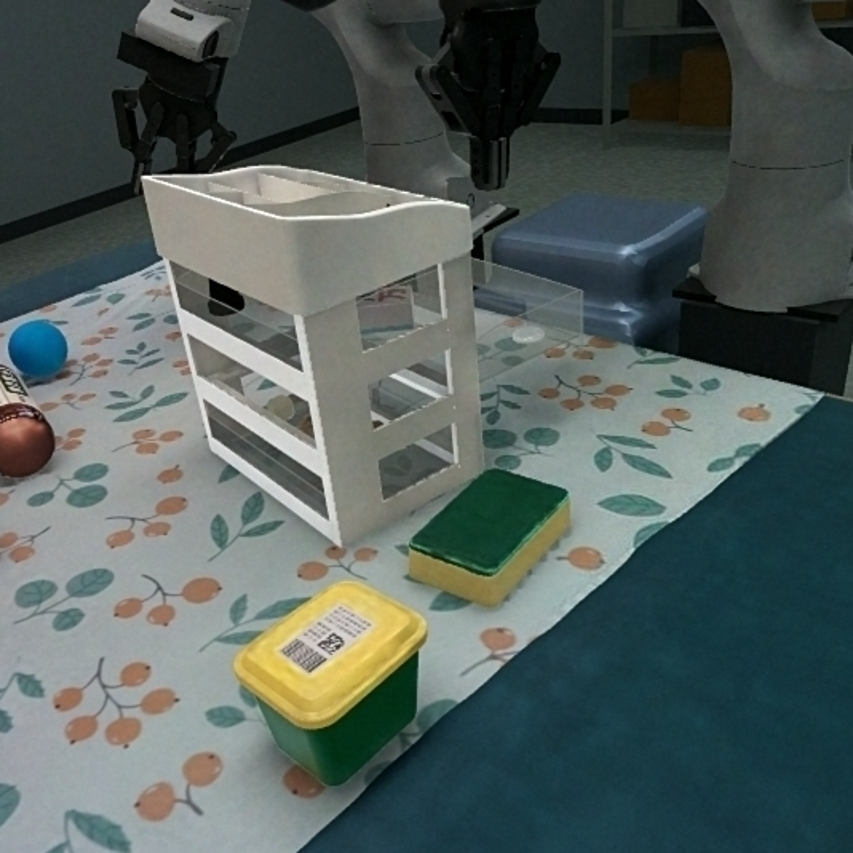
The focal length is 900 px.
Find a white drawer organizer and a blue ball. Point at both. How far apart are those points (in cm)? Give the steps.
White drawer organizer: pixel (417, 333), depth ~ 63.4 cm
Blue ball: pixel (43, 360), depth ~ 98.3 cm
Gap across the image ~ 38.7 cm
Depth gap = 98.3 - 63.4 = 34.9 cm
Straight-line distance = sqrt(gap across the image**2 + depth gap**2) = sqrt(38.7**2 + 34.9**2) = 52.1 cm
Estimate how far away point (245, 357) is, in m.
0.67
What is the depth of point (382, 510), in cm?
67.6
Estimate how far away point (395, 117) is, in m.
1.15
